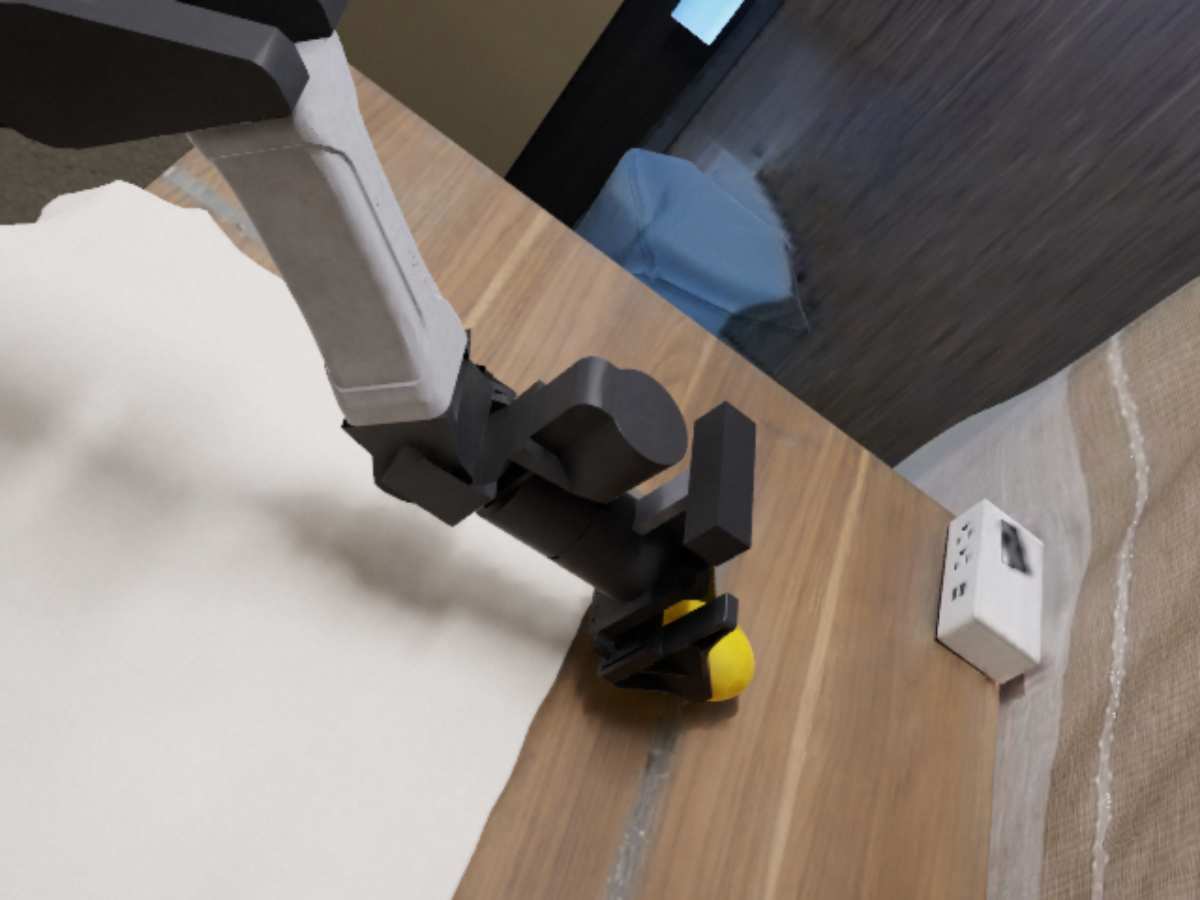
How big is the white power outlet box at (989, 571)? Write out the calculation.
Real size ≈ 14.9 cm
Endpoints: (986, 674), (992, 504)
Size in the image = sqrt((992 - 986)^2 + (674 - 504)^2) = 170 px
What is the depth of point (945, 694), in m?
0.95
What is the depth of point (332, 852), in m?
0.62
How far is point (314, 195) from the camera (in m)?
0.52
